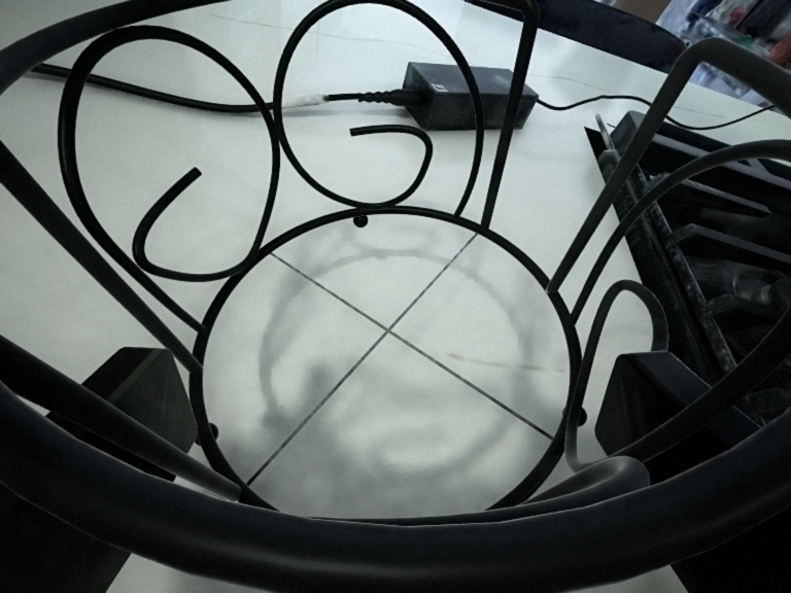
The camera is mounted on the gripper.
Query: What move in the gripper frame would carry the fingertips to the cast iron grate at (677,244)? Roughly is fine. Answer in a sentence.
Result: You'd move 19 cm right, 4 cm down and 17 cm forward.
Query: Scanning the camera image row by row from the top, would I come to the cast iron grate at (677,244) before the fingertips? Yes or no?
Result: Yes.
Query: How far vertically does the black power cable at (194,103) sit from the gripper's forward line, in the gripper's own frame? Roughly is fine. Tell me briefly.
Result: Target offset 5 cm up.
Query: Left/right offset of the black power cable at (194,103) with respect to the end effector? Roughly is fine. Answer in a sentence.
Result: That's 13 cm left.
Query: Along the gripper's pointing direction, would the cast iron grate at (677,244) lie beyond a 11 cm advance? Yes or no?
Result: yes
